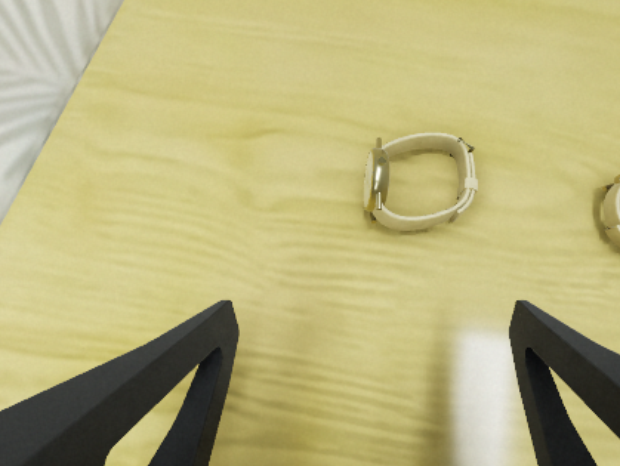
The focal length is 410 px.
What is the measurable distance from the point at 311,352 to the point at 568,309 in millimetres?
127

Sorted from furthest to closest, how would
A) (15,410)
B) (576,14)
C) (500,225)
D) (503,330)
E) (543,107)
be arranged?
(576,14) → (543,107) → (500,225) → (503,330) → (15,410)

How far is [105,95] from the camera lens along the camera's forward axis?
28.7 centimetres

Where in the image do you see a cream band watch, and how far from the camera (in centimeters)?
[382,173], 19.4 centimeters

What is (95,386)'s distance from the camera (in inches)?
3.14

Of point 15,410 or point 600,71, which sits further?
point 600,71

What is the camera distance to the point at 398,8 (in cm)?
28.2

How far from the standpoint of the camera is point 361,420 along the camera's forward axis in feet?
0.577

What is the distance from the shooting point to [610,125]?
21.7 centimetres

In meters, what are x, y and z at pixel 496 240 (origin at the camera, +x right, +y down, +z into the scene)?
(0.099, 0.004, 0.200)

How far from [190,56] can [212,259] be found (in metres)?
0.143

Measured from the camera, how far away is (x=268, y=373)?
19.3 centimetres

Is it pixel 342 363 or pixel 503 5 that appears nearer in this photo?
pixel 342 363

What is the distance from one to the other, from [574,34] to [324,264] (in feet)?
0.717

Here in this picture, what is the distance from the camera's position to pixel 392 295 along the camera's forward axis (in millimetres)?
198

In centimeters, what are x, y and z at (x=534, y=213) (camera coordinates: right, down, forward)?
(12.1, -1.0, 20.3)

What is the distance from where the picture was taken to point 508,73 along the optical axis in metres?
0.245

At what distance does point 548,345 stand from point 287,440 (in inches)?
5.08
